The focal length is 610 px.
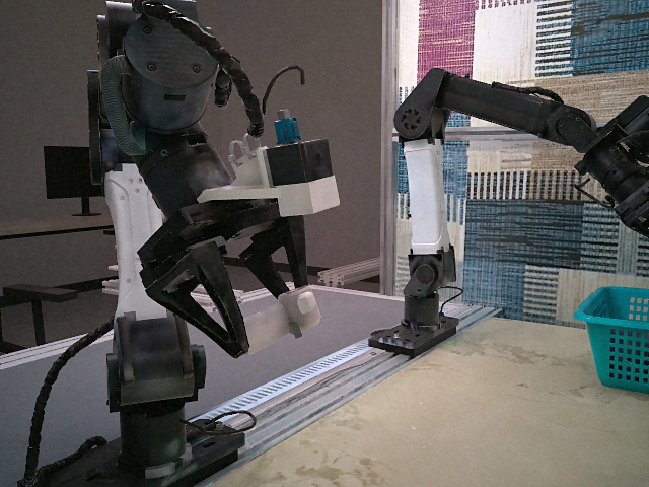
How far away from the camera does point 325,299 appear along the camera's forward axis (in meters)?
1.443

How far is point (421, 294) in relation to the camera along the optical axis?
41.54 inches

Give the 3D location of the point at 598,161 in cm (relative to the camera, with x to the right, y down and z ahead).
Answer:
(40.5, -12.1, 90.3)

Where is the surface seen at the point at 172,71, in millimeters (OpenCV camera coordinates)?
(-92, -105, 372)

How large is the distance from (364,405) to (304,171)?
0.508m

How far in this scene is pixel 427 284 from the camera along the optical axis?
3.436 feet

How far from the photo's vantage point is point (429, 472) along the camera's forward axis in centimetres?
63.1

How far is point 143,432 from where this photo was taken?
0.575m

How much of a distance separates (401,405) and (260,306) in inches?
24.51

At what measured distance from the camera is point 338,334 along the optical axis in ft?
3.769

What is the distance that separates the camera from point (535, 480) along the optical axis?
614 millimetres

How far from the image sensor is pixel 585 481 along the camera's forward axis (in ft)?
2.004

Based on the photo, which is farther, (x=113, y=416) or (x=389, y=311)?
(x=389, y=311)

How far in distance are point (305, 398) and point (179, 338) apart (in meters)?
0.318

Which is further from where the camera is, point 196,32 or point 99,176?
point 99,176

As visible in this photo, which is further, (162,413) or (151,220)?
(151,220)

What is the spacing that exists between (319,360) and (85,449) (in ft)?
1.391
